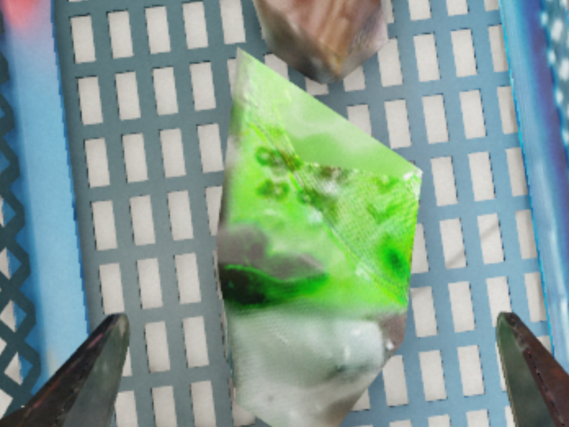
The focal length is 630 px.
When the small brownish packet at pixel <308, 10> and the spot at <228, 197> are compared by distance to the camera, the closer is the spot at <228, 197>.
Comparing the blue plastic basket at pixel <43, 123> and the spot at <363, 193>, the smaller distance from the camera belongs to the spot at <363, 193>.
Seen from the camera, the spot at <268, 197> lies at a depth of 0.207 meters.
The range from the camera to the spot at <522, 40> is 0.269 meters.
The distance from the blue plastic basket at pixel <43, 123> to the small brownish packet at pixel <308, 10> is 0.122 meters.
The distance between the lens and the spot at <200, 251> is 0.273 meters.
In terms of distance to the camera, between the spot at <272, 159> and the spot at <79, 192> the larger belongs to the spot at <79, 192>.
